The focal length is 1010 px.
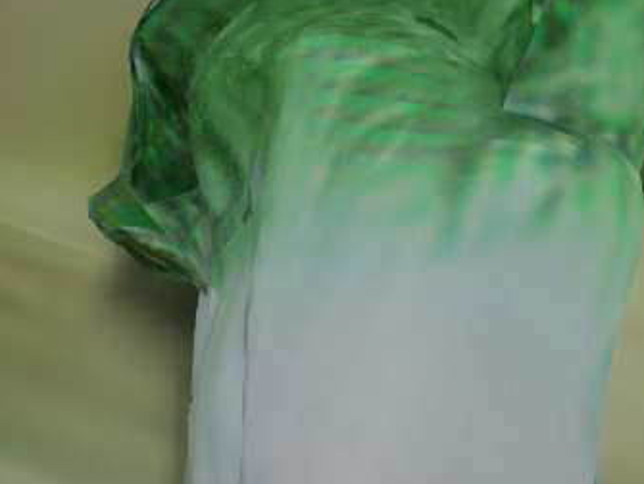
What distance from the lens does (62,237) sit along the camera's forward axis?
25.1 cm

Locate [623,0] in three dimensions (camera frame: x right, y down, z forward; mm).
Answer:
(48, -39, 160)

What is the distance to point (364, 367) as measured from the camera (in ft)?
0.541

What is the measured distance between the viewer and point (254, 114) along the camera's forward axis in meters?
0.191

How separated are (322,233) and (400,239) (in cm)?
1.5

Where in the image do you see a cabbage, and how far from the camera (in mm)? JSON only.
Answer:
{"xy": [462, 258], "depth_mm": 161}

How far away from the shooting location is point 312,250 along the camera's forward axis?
0.562 ft

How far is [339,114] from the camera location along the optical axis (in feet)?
0.566

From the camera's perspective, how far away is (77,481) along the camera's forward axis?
234mm

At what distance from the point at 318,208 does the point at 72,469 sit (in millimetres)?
102

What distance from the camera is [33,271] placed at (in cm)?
24.8

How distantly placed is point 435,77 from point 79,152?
0.118 meters

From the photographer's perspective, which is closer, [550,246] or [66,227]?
[550,246]

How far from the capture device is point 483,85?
17.4 centimetres

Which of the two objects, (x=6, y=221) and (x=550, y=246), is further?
(x=6, y=221)

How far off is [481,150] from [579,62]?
2.3cm

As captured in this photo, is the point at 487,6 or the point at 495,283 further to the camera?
the point at 487,6

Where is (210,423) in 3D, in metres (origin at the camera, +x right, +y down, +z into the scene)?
(-0.019, 0.031, 0.177)
